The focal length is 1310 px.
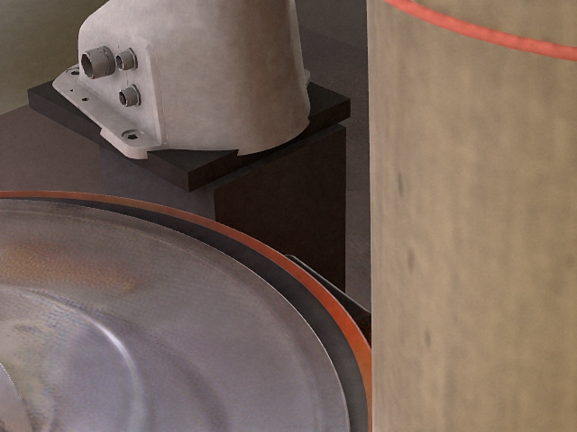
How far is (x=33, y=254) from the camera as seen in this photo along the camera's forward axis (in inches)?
30.60

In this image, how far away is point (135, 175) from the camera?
40.33 inches

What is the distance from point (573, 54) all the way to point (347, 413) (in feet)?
1.178

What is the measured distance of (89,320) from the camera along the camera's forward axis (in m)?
0.709

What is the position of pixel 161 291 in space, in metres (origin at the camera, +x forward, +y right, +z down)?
(0.750, -0.073, 0.043)

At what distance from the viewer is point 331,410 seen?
669 mm

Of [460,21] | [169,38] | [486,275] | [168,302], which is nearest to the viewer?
[460,21]

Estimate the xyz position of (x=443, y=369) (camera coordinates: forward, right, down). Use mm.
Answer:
(441, 52, 52)

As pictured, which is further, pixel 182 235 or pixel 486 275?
pixel 182 235

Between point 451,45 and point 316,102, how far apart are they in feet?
2.179

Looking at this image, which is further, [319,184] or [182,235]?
[319,184]

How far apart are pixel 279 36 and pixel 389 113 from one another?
1.813 ft

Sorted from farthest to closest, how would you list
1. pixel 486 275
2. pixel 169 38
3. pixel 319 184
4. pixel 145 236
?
1. pixel 319 184
2. pixel 169 38
3. pixel 145 236
4. pixel 486 275

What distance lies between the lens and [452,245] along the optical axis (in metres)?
0.411

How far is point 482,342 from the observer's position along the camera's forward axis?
1.371 ft

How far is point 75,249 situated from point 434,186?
0.415 m

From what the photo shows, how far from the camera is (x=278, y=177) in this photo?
999mm

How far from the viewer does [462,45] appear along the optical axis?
37.1 centimetres

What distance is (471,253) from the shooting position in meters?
0.405

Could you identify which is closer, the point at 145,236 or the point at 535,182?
the point at 535,182

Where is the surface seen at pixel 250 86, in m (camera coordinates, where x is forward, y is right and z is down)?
(0.960, -0.028, -0.095)

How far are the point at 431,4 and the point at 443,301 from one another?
0.337 ft

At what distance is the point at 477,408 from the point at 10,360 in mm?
306
